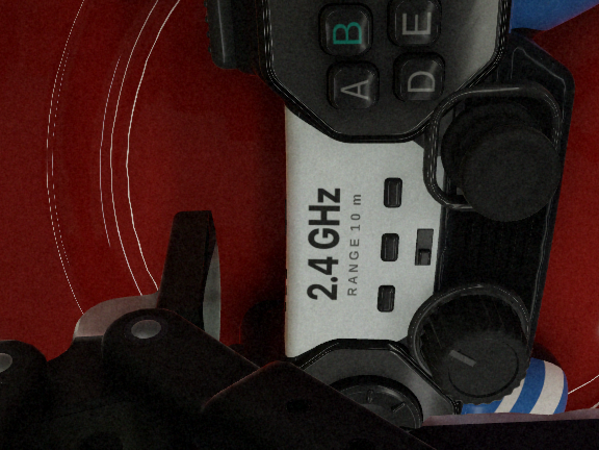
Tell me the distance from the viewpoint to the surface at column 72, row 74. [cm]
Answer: 18.1 cm
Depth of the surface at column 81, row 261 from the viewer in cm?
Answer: 20.1 cm
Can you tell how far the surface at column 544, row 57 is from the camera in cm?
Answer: 15.7 cm
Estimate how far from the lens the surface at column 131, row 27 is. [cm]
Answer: 18.4 cm
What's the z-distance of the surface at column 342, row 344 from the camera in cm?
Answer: 18.0 cm
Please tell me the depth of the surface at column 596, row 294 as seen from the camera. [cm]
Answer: 22.2 cm
